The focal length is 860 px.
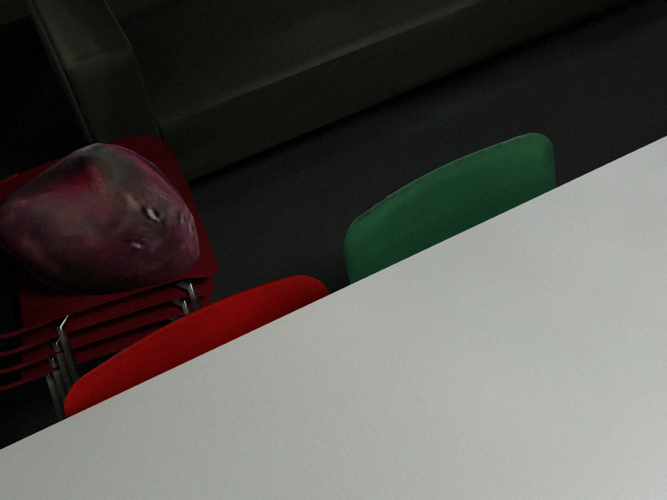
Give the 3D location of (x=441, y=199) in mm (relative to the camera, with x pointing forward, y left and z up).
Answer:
(1630, -203, 95)

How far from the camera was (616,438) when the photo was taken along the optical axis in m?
1.259

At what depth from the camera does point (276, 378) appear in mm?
1368

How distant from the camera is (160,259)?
165.0 centimetres

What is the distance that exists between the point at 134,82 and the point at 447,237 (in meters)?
0.948

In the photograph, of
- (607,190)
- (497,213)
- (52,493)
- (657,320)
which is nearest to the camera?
(52,493)

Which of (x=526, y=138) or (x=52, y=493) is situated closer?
(x=52, y=493)

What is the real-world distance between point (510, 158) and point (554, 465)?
2.074 ft

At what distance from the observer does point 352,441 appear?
4.226ft

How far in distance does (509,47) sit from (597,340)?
5.179 feet

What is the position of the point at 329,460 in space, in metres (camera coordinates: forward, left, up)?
(1.271, 0.006, -0.311)

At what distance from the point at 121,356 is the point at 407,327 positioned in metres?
0.468

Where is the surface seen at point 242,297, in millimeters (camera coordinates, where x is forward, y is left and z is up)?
(1452, 154, -80)

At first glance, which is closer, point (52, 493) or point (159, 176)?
point (52, 493)

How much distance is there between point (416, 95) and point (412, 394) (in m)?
1.718

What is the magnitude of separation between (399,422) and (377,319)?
0.628 feet

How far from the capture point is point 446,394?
1.327 meters

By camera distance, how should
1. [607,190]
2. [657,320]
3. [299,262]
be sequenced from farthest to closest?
[299,262]
[607,190]
[657,320]

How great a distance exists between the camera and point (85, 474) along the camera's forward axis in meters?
1.287

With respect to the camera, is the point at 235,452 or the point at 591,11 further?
the point at 591,11

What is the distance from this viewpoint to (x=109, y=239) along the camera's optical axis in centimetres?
161.1

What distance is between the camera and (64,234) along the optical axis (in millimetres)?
1582

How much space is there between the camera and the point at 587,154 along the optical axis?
2642mm
